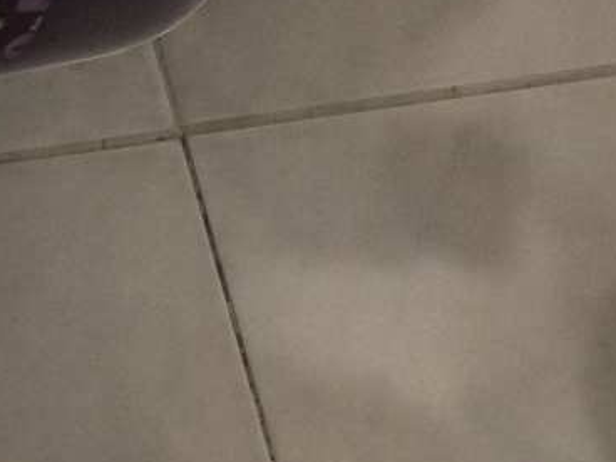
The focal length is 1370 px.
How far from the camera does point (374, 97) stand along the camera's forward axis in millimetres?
315

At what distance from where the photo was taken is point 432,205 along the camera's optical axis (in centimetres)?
32.2

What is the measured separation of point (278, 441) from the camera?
36.2 centimetres

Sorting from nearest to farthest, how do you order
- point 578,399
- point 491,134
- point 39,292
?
1. point 491,134
2. point 578,399
3. point 39,292

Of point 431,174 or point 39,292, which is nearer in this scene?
point 431,174

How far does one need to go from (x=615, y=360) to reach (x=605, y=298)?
0.055 feet

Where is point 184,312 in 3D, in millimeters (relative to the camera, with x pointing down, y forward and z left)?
(21, 353, 32)

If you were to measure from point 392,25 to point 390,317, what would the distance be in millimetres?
74

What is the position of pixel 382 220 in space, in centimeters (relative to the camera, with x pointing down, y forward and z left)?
(-0.3, 32.7, -1.8)

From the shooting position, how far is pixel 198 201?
0.339 m

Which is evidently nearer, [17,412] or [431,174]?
[431,174]

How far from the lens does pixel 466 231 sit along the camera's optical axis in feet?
1.057

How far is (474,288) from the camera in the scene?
1.075 feet

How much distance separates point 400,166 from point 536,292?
44 mm

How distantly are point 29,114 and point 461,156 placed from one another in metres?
0.108

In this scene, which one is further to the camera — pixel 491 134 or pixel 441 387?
pixel 441 387

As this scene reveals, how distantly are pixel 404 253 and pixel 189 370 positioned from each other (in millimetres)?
70

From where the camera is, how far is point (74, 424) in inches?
14.88

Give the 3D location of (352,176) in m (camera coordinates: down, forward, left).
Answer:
(-0.013, 0.324, -0.011)

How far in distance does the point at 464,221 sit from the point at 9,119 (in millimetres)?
116

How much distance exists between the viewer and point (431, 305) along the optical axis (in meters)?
0.333

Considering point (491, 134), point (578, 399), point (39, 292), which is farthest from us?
point (39, 292)

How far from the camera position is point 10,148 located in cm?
34.7
